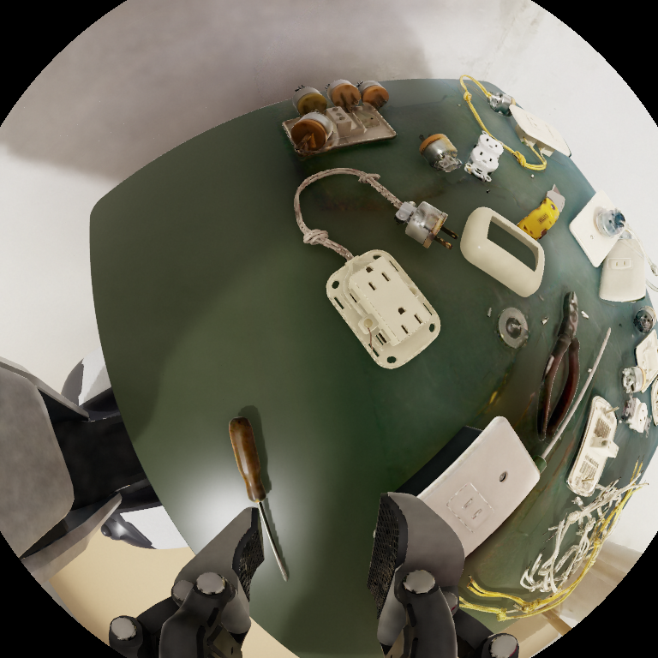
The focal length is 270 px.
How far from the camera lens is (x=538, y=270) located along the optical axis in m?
0.19

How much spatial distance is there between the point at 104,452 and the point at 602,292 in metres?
0.93

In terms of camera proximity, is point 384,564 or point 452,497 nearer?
point 384,564

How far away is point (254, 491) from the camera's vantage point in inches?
6.56

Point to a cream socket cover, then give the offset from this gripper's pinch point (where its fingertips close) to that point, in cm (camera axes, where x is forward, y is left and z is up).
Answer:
[476, 254], offset (10.9, -13.5, 14.5)

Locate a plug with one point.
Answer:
[423,225]

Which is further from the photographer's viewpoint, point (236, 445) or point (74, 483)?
point (74, 483)

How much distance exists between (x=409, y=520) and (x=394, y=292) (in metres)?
0.15

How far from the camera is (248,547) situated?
0.223 feet

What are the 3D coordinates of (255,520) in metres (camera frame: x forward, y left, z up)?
(0.079, 0.027, -0.071)

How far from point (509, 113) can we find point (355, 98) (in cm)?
26.7

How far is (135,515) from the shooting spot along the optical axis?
43.1 cm

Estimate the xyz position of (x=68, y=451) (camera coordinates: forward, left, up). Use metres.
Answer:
(0.302, 0.516, -0.243)

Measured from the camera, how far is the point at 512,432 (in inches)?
5.38

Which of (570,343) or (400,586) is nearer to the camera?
(400,586)

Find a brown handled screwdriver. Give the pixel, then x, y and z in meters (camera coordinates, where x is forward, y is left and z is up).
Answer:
(244, 428), at (0.174, 0.060, -0.071)

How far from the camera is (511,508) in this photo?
126 millimetres

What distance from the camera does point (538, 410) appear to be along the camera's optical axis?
18.5cm

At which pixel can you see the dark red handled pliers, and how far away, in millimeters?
(560, 347), 189 millimeters

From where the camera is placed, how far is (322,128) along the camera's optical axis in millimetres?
203

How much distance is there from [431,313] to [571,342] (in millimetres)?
168
